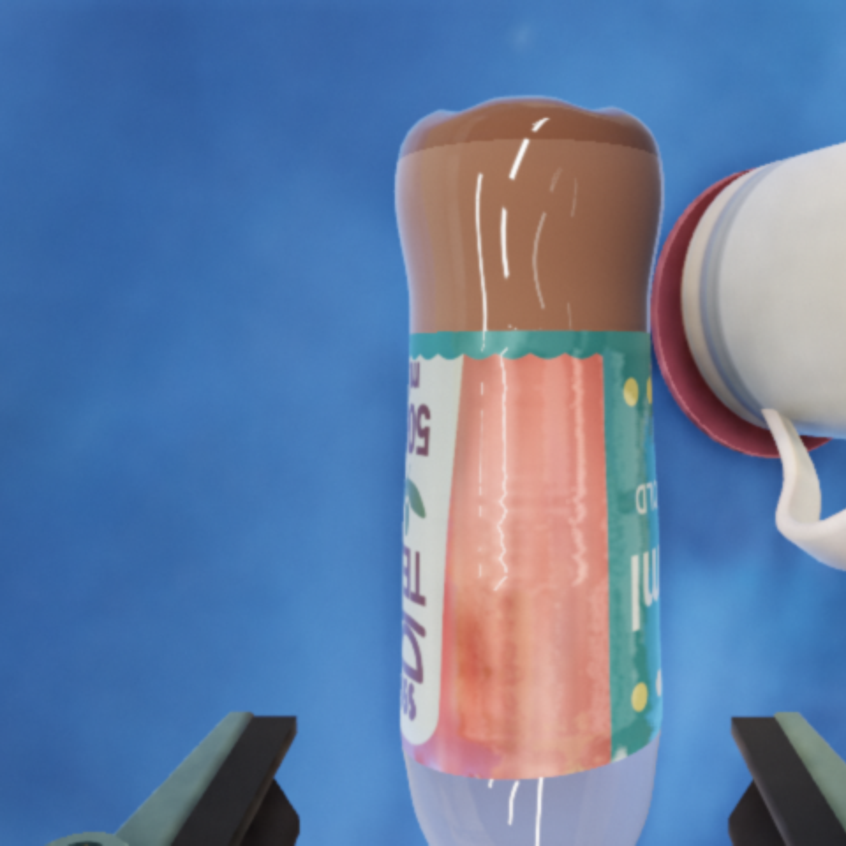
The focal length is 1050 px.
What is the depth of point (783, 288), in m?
0.26
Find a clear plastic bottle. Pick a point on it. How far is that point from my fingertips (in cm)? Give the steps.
Where the fingertips would meet: pixel (514, 742), depth ≈ 19.5 cm
Clear plastic bottle: pixel (494, 487), depth ≈ 22.9 cm
Forward = object depth − fingertip depth = 22.9 − 19.5 = 3.4 cm
Right of the fingertips ≈ -0.4 cm
Down from the fingertips ≈ -4.5 cm
Total distance = √(forward² + right² + down²) = √(3.4² + (-0.4)² + (-4.5)²) = 5.7 cm
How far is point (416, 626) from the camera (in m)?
0.24
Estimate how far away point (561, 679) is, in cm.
23.0
